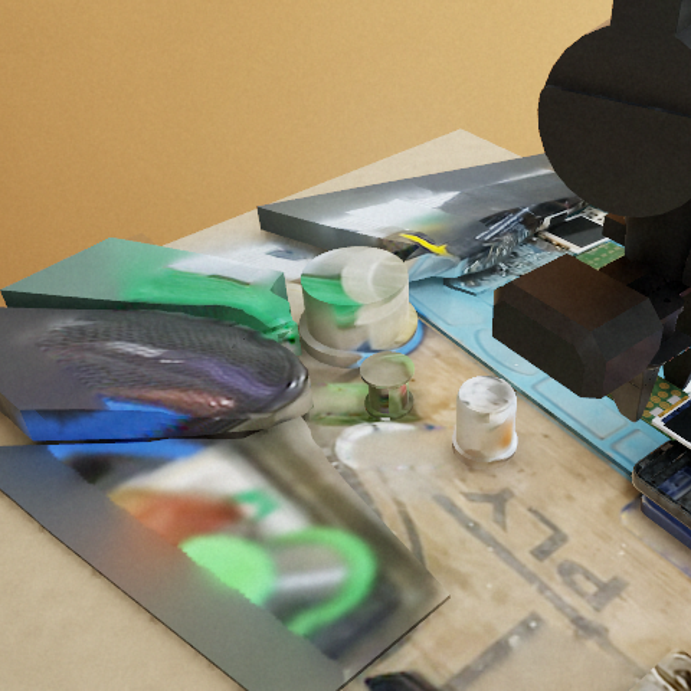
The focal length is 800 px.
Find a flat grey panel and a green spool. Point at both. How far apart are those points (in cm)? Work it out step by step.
Flat grey panel: at (281, 530), depth ≈ 40.7 cm
Green spool: at (380, 373), depth ≈ 46.5 cm
Difference in the image plane ≈ 9.1 cm
Depth difference = 46.5 − 40.7 = 5.8 cm
Distance = √(difference in the image plane² + depth difference²) = √(9.1² + 5.8²) = 10.8 cm
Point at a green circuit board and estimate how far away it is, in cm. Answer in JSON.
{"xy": [668, 393], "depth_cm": 41.5}
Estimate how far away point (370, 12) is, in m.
1.00
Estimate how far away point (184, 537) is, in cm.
40.4
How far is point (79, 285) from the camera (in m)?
0.53
